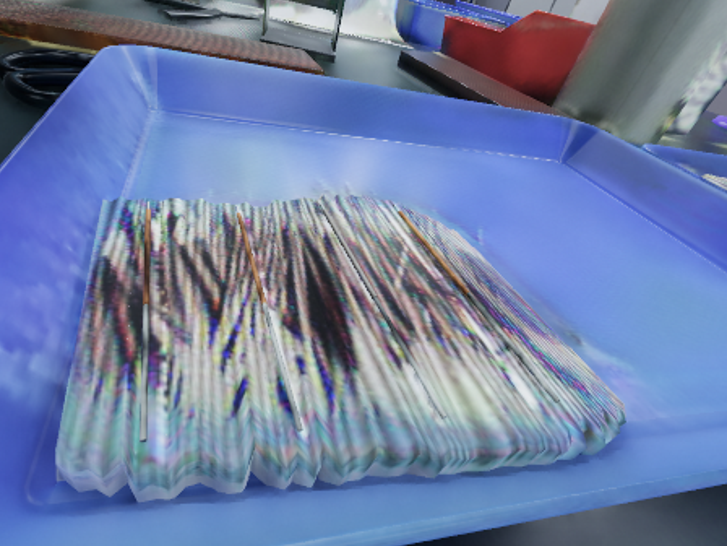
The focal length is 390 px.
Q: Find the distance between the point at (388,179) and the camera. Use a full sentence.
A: In this image, the depth of the point at (388,179) is roughly 230 mm.
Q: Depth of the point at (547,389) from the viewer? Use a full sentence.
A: The camera is separated from the point at (547,389) by 97 mm.
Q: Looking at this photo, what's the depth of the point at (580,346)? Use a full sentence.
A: The distance from the camera to the point at (580,346) is 151 mm.
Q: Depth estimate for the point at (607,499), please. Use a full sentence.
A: The depth at the point at (607,499) is 70 mm.
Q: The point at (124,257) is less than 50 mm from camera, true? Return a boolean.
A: false
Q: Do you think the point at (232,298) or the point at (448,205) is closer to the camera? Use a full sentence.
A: Looking at the point at (232,298) and the point at (448,205), what sits nearer the lens is the point at (232,298).
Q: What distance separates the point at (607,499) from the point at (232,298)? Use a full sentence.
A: The estimated distance from the point at (232,298) to the point at (607,499) is 90 mm.
